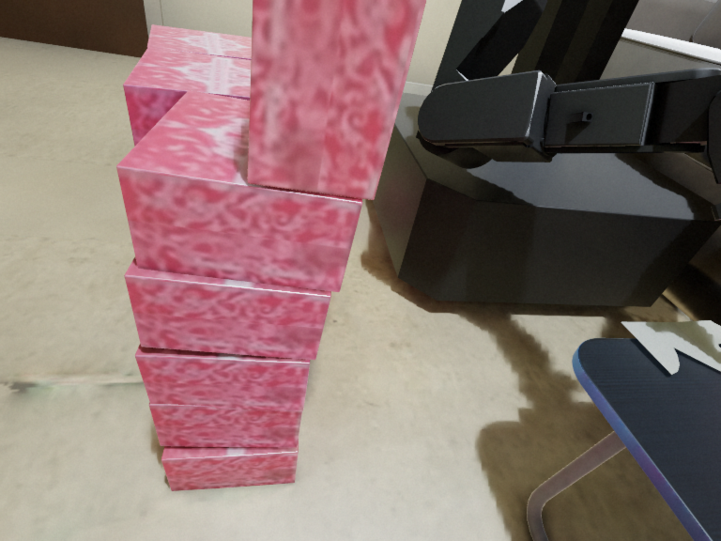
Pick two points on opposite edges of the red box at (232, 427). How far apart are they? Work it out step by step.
True span ≈ 14.0 cm
Endpoints: (154, 423), (299, 432)
Span in the image = √((299 - 154)² + (432 - 423)²) = 145 px
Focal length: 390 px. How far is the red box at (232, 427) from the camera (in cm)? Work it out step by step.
Depth = focal length × true span / span in the image = 390 × 14.0 / 145 = 37.7 cm
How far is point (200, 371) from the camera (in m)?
0.331
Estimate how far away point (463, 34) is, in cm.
53.6
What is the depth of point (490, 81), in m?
0.485
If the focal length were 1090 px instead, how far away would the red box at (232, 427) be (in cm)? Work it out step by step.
Depth = focal length × true span / span in the image = 1090 × 14.0 / 145 = 105.2 cm
